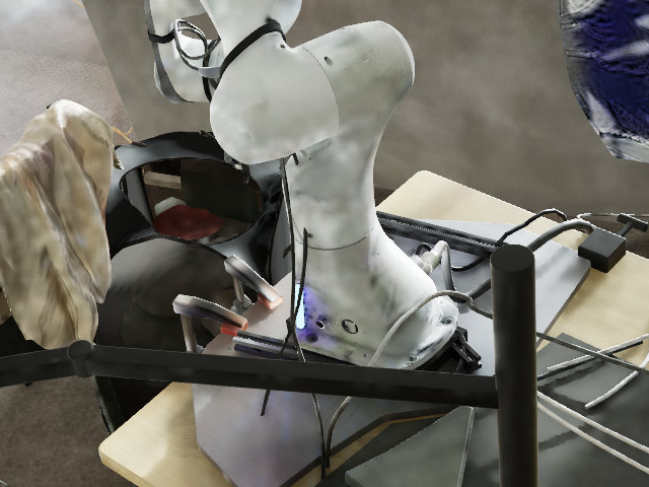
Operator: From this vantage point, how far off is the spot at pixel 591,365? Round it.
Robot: 174 centimeters
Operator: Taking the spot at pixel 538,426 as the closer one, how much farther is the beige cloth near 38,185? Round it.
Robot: 31 centimeters
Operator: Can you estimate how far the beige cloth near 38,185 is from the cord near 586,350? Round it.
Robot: 81 centimeters
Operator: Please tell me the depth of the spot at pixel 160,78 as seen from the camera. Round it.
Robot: 212 centimeters
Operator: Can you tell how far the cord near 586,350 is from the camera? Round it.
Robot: 170 centimeters
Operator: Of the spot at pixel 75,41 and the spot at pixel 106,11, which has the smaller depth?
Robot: The spot at pixel 106,11
